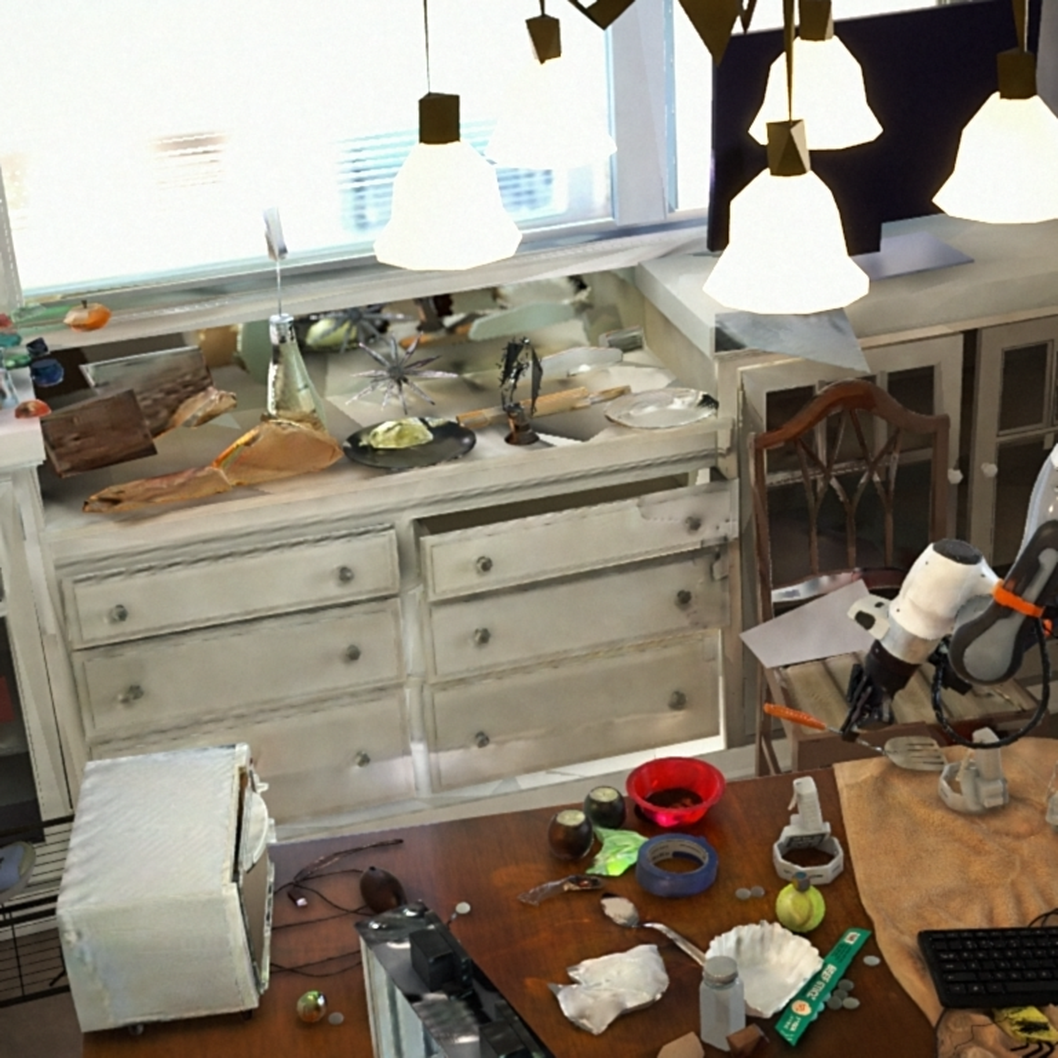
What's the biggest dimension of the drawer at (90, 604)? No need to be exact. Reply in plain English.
around 2 feet
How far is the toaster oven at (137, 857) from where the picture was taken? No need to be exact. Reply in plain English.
Looks like 8 feet.
